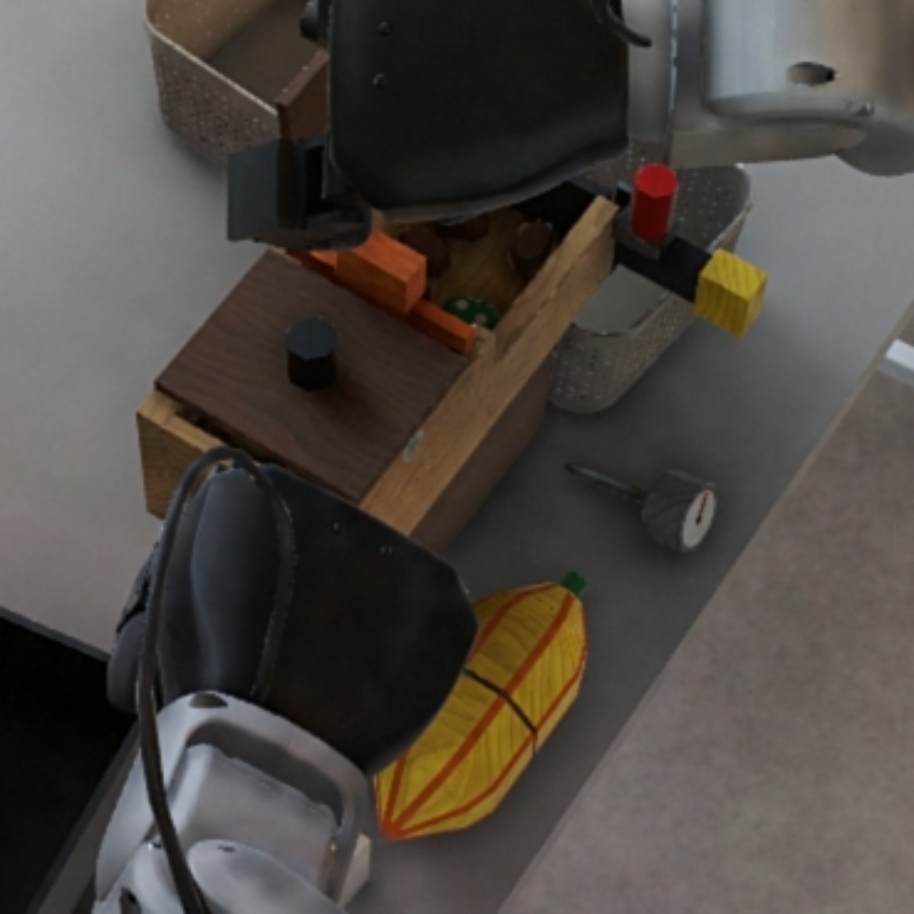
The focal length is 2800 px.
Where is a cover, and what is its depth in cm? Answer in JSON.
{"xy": [281, 352], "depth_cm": 91.7}
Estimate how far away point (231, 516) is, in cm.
74.7
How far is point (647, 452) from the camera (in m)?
1.061
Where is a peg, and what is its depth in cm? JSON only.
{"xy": [652, 206], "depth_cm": 97.1}
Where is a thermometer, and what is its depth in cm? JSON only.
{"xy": [677, 526], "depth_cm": 101.6}
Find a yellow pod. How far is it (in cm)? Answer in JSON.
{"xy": [526, 627], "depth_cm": 96.6}
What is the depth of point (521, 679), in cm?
95.6
